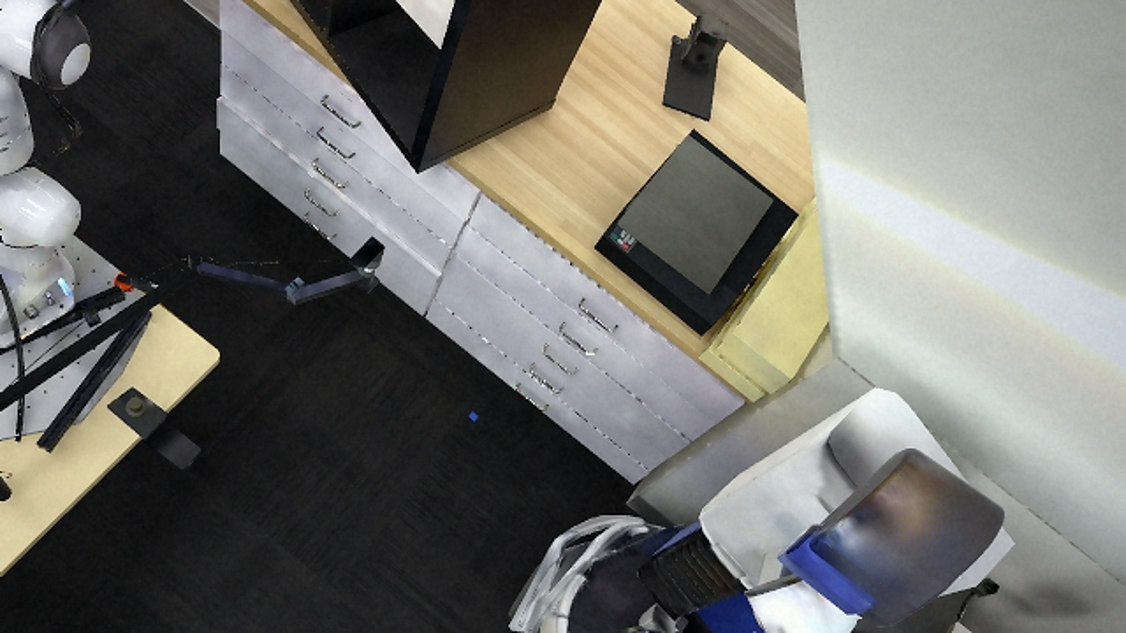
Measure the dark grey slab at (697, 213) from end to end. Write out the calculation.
True span: about 24.5 cm
Edges: (652, 179), (741, 247)
Span in the image = sqrt((741 - 652)^2 + (247 - 179)^2) = 112 px
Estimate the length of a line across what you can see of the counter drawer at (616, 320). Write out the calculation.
True span: about 76.3 cm
Edges: (475, 208), (731, 412)
Span in the image = sqrt((731 - 475)^2 + (412 - 208)^2) = 327 px
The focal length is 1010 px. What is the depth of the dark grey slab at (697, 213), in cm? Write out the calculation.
Distance = focal length * true span / span in the image = 1010 * 24.5 / 112 = 220.9 cm
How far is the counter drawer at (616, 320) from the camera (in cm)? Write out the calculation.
Distance = focal length * true span / span in the image = 1010 * 76.3 / 327 = 235.7 cm
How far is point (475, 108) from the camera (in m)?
2.138
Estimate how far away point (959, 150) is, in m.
1.522
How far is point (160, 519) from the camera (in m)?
2.591
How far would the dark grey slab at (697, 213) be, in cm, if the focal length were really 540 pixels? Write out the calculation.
Distance = focal length * true span / span in the image = 540 * 24.5 / 112 = 118.1 cm
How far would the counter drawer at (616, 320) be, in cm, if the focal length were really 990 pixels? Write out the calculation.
Distance = focal length * true span / span in the image = 990 * 76.3 / 327 = 231.0 cm
